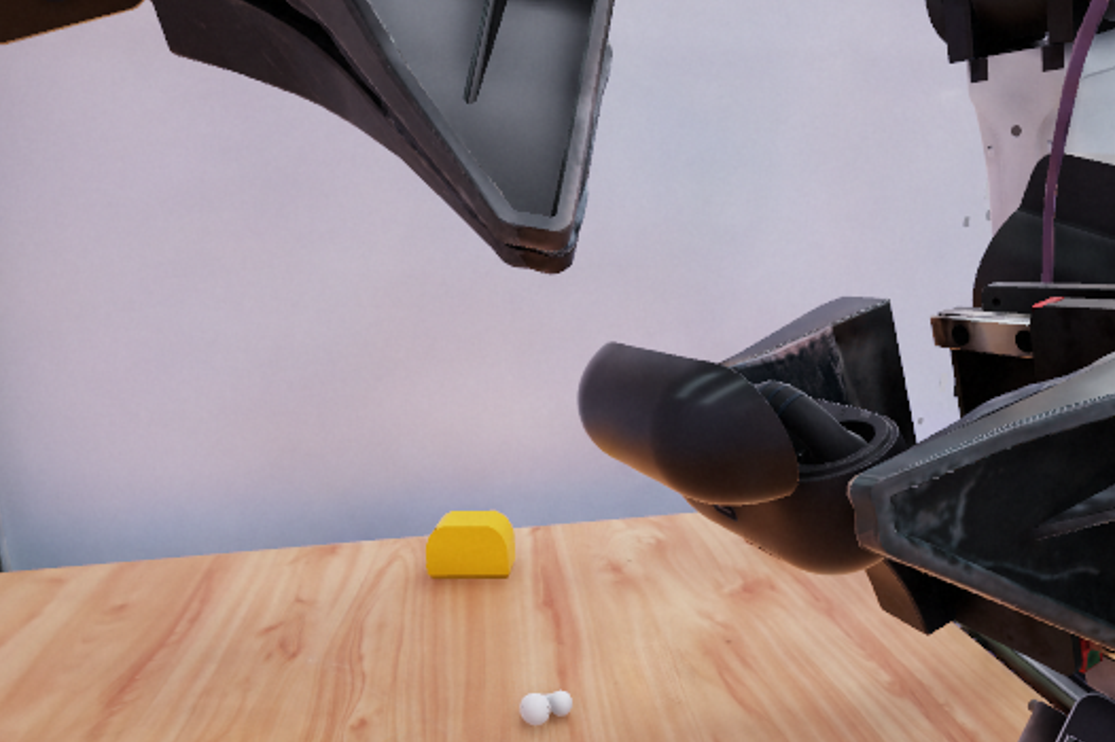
object width the yellow toy brick: 0.06 m.
farther target (the yellow toy brick, the black charging case at (702,403)): The yellow toy brick.
